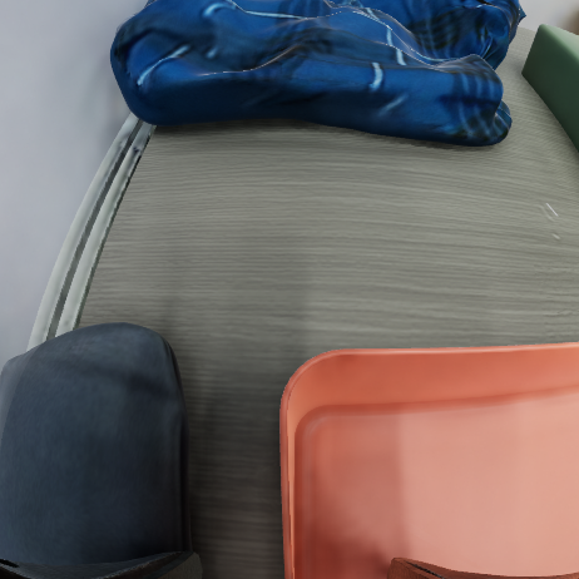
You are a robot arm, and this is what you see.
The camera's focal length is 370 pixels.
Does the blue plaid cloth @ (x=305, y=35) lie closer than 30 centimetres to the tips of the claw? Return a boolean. true
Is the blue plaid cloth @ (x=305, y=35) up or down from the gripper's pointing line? up
